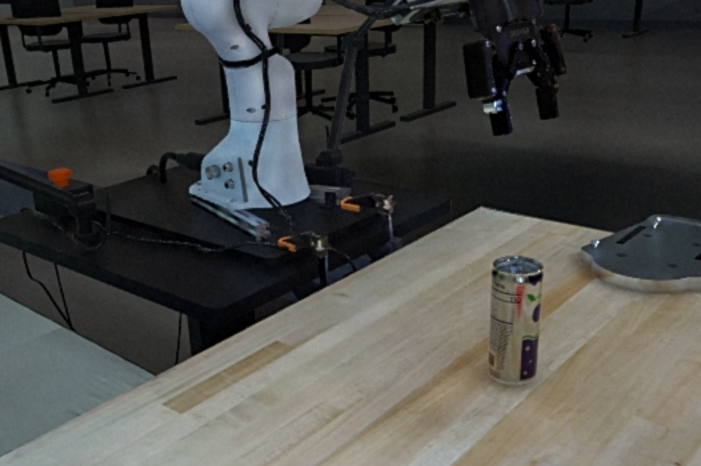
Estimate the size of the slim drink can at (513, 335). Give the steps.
Actual size ≈ 14.1 cm
Endpoints: (510, 384), (518, 255)
Size in pixels = √((518 − 510)² + (384 − 255)²) = 129 px
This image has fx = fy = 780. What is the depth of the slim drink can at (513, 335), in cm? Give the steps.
Distance = focal length × actual size ÷ size in pixels = 780 × 14.1 ÷ 129 = 85.3 cm
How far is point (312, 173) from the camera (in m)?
1.476
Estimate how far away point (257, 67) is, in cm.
121.9
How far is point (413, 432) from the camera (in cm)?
79.0
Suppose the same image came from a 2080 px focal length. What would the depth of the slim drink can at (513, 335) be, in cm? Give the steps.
Distance = focal length × actual size ÷ size in pixels = 2080 × 14.1 ÷ 129 = 227.3 cm
